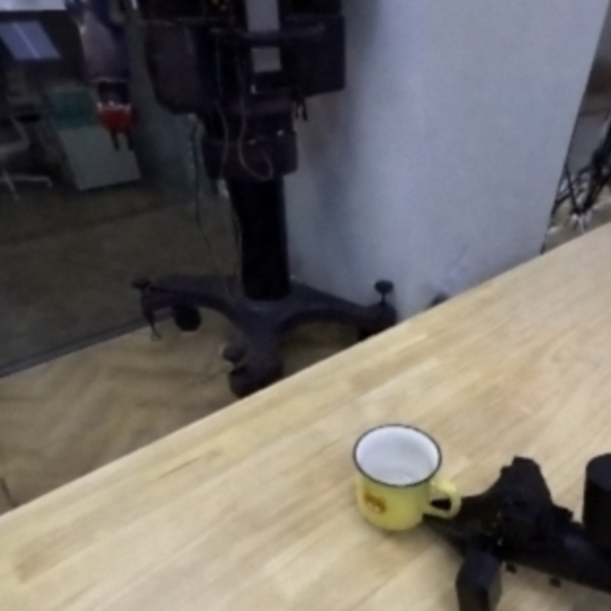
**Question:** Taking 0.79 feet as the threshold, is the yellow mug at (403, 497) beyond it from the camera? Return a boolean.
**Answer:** True

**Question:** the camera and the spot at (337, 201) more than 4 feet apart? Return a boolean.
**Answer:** True

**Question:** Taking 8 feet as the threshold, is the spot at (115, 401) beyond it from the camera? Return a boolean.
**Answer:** False

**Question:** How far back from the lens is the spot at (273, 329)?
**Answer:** 6.0 feet

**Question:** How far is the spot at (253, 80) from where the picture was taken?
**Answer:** 5.2 feet

